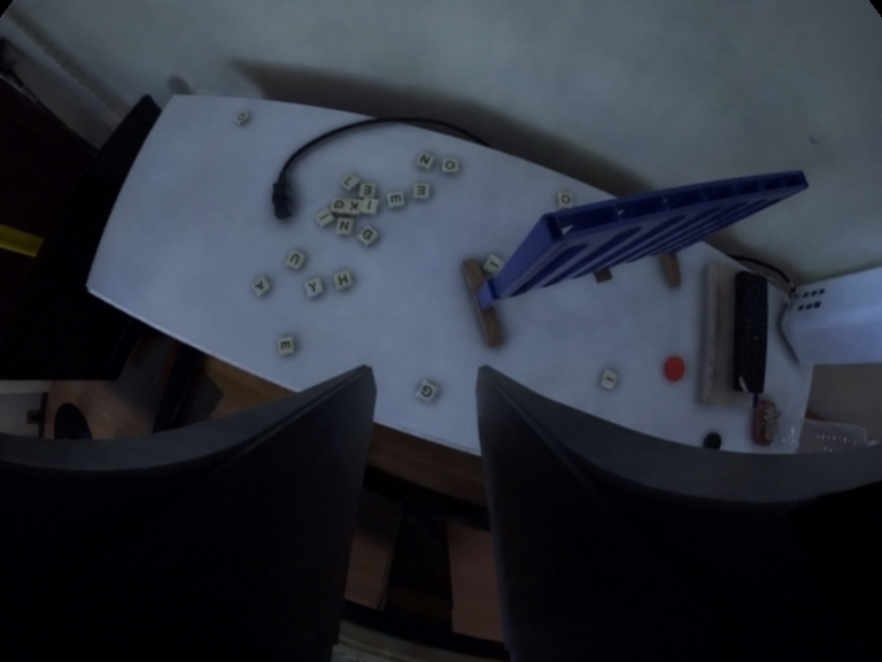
> The gripper must shift which way to line up with the blue slatted rack located at (705, 202), left or right?
right
> Is the black power cable located at (283, 209) on the left or right of the gripper as seen in the photo?
left
> How far in front of the tool tip does the blue slatted rack located at (705, 202) sit along the approach axis, ignoring sideways offset? (Unit: inches) Just the number.
4.5
> What is the distance that the fingertips are from the surface at (385, 397)? (Unit: inches) Just the number.
12.4
> how far left-right is the surface at (775, 178) relative to the hand
(Unit: inches) Just the number. Use signs: + is right.
+10.1
